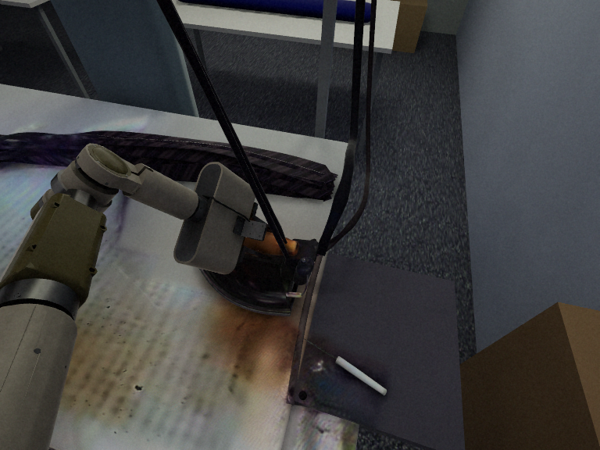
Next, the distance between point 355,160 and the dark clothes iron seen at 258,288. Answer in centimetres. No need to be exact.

About 191 centimetres.

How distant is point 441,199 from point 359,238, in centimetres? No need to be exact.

About 68 centimetres.

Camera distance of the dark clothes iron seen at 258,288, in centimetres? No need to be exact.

About 61 centimetres.

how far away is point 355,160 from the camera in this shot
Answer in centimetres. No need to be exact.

About 235 centimetres.

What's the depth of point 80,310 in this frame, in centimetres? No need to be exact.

About 62 centimetres.

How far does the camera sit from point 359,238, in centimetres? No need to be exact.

About 190 centimetres.

